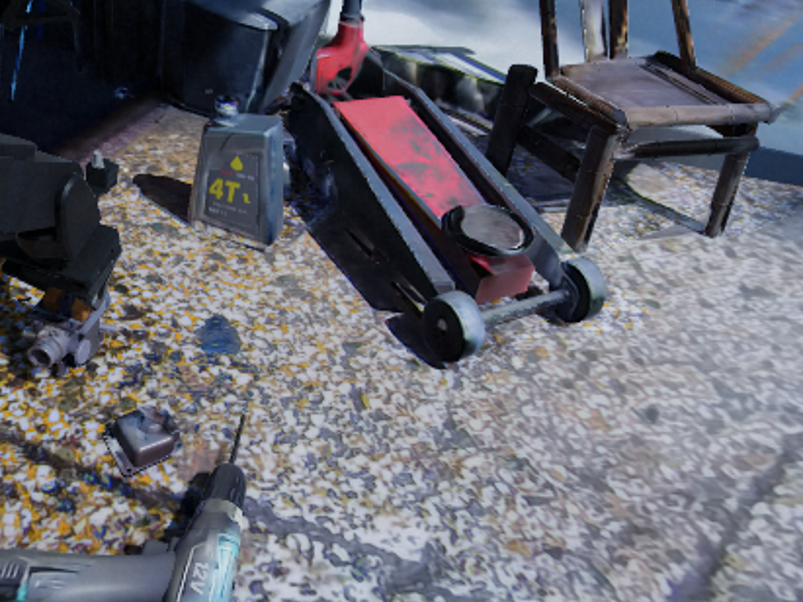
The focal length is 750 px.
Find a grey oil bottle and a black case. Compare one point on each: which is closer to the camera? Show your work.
Grey oil bottle: at (241, 194), depth: about 100.4 cm
Black case: at (225, 20), depth: about 122.4 cm
Comparison: 100.4 < 122.4
Closer: grey oil bottle
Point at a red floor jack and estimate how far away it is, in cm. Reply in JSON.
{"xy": [350, 114], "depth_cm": 113.3}
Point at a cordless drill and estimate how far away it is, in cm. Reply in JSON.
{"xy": [0, 591], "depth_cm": 57.1}
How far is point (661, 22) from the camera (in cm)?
201.3
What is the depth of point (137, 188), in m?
1.131
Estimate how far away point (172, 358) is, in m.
0.857
